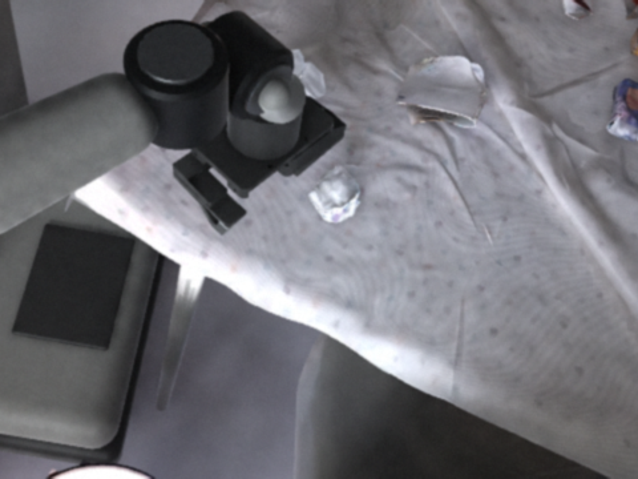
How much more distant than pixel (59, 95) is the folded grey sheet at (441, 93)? 454 mm
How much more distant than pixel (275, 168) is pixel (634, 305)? 214 mm
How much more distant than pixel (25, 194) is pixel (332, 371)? 608 mm
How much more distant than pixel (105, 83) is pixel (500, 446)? 572 mm
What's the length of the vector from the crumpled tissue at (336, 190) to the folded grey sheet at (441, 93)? 176 mm
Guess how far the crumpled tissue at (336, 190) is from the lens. 893 mm
